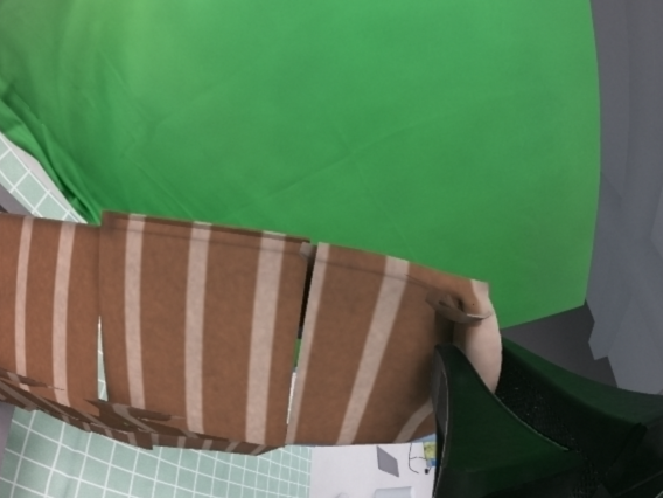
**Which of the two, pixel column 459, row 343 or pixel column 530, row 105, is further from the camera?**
pixel column 530, row 105

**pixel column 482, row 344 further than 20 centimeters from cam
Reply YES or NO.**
NO.

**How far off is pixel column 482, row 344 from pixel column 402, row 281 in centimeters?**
3.3

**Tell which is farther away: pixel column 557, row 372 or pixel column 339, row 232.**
pixel column 339, row 232

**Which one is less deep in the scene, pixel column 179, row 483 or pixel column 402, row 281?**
pixel column 402, row 281

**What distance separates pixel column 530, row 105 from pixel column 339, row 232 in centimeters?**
33.3

